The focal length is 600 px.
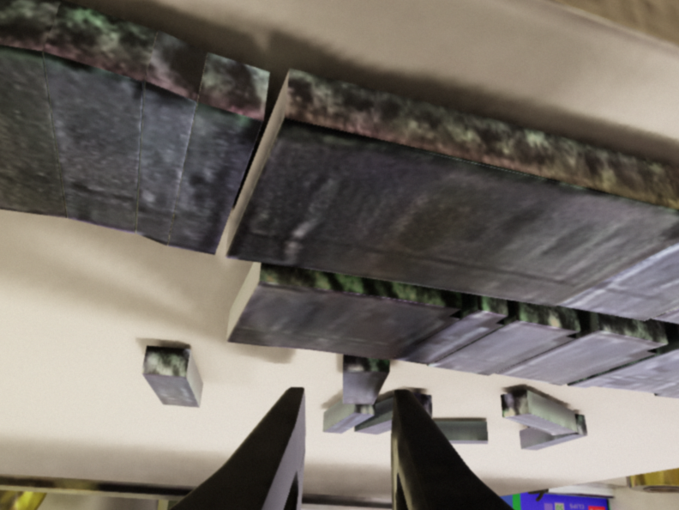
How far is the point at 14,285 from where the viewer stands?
0.090m

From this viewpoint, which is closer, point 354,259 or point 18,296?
point 354,259

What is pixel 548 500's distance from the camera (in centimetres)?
66.8

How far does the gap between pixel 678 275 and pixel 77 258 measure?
75 mm

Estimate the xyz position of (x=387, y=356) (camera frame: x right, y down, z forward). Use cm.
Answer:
(0.8, 1.6, 9.4)

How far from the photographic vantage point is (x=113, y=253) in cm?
8.0

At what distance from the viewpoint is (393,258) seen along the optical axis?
64mm

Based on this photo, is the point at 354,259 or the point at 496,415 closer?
the point at 354,259

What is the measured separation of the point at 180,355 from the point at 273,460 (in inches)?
1.46

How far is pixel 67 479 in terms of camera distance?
0.315 m

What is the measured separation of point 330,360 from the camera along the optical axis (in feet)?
0.386

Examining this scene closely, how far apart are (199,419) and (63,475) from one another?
0.171 metres

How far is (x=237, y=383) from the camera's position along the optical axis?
0.444ft

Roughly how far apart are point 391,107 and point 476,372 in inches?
2.51

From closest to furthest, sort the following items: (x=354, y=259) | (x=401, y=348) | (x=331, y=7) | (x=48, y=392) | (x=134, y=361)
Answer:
(x=331, y=7) < (x=354, y=259) < (x=401, y=348) < (x=134, y=361) < (x=48, y=392)

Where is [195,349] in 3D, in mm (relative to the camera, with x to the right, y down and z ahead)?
(-28, 18, 115)

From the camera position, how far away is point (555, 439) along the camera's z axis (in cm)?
15.0

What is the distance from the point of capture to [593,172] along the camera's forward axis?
2.05 inches

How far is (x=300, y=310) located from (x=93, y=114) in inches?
1.57

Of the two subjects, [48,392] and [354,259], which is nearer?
[354,259]

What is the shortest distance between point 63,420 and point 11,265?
111 mm

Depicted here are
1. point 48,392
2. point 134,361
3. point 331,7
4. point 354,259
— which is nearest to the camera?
point 331,7

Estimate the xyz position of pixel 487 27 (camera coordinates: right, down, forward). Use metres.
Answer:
(0.011, -0.017, 0.044)
